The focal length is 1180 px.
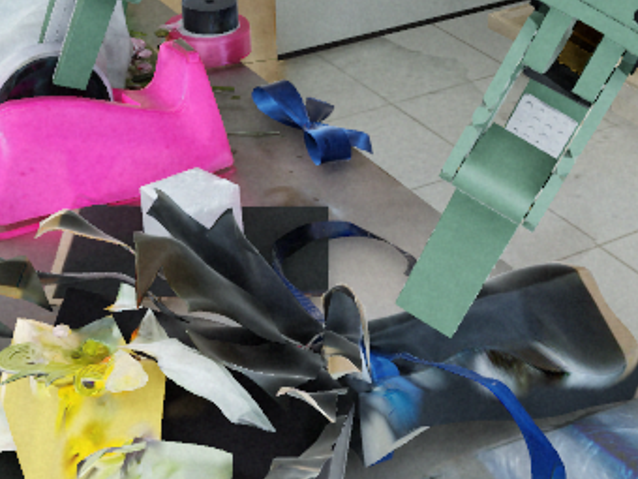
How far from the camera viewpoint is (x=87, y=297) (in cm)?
64.7

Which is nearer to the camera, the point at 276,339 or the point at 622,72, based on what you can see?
the point at 622,72

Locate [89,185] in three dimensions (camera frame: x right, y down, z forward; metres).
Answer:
(-0.163, -0.039, 0.848)

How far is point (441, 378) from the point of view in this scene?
2.024ft

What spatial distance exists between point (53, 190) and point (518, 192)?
54.6 centimetres

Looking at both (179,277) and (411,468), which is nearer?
(179,277)

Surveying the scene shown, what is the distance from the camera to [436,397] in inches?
24.33

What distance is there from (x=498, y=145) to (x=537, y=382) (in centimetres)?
30.7

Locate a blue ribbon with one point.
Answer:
(331,147)

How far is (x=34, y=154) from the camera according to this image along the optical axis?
819mm

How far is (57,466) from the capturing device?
0.536 meters

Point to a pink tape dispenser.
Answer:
(74,154)

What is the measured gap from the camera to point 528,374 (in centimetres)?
64.0

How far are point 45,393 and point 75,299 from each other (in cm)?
9.6

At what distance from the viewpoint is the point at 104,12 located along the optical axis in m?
0.806

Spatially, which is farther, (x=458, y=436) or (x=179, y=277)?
(x=458, y=436)

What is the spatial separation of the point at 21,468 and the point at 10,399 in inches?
1.37

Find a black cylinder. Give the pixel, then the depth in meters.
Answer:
(199, 6), 1.068 meters

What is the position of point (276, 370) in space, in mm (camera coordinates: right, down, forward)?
(-20, 62, 557)

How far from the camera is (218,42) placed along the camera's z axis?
105.9 centimetres
